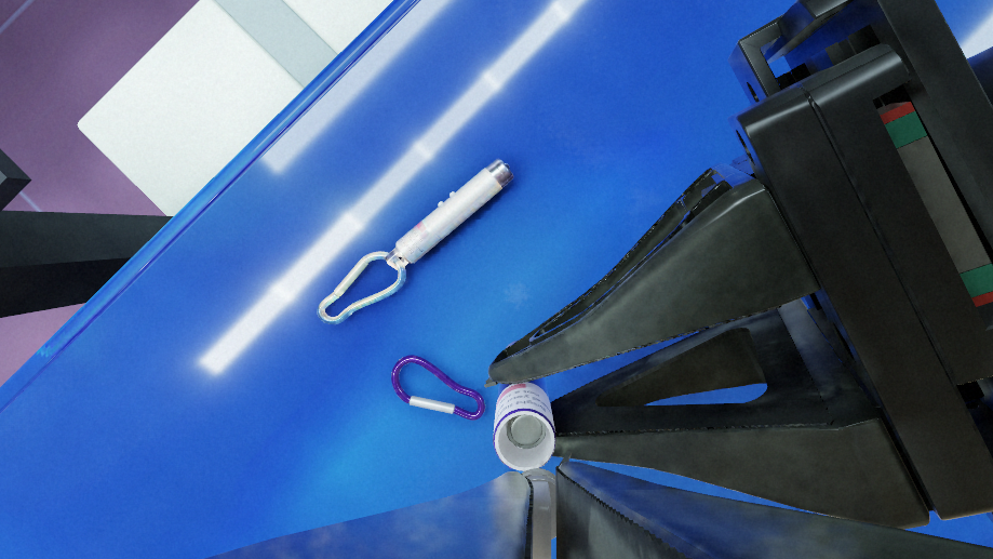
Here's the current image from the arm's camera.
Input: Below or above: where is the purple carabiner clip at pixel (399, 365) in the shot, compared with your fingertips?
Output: Above.
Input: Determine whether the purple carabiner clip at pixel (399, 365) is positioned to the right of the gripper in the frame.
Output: No.
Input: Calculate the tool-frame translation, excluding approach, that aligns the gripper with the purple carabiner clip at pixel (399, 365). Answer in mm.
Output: 58 millimetres left, 18 millimetres down.
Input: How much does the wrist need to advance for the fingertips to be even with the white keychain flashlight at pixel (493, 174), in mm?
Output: 147 millimetres.
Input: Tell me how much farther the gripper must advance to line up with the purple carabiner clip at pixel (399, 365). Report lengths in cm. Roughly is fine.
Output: 16 centimetres.
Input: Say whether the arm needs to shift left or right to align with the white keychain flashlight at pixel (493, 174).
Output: Left.
